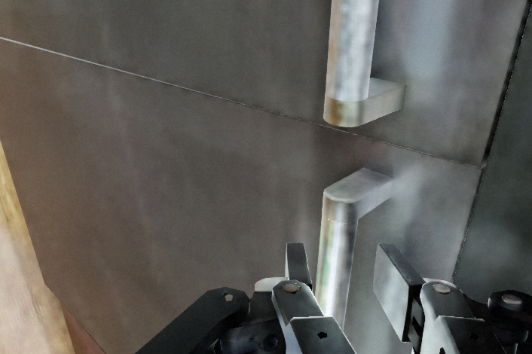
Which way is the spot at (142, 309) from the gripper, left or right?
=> Left
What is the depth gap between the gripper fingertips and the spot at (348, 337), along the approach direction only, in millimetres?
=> Around 29 millimetres
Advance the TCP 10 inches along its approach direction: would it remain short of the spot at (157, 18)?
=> No
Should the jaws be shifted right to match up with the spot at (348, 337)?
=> Yes
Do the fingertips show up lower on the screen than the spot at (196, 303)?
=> No
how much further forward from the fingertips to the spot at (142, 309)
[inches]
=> Around 8.2 inches
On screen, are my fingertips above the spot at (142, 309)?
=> Yes
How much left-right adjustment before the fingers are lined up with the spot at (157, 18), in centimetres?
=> Left: 9.2 centimetres
